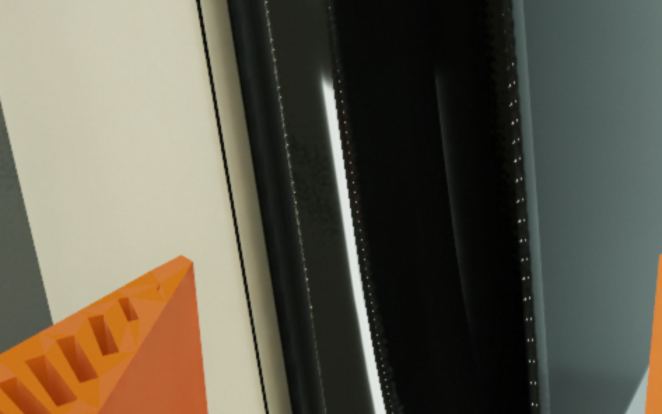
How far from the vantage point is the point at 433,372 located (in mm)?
164

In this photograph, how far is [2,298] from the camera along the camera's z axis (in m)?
0.197

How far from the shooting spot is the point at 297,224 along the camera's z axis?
6.18 inches

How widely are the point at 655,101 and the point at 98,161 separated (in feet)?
0.449

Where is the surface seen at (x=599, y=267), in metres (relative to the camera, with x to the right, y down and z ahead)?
(0.056, 0.013, 0.197)

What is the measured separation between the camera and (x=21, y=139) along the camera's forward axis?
0.581 ft

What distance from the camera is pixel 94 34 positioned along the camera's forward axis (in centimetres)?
15.9

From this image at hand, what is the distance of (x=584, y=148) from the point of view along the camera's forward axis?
18.3 centimetres

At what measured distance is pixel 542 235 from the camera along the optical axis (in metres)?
0.165

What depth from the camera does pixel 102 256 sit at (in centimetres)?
17.6

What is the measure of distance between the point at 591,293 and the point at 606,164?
2.7cm

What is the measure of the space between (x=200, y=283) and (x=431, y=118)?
4.8cm

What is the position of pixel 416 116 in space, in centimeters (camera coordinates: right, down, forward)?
(1.4, -1.5, 15.7)

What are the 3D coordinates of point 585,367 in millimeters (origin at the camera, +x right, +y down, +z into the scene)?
(52, 32, 193)

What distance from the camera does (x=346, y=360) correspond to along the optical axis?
15.4 centimetres
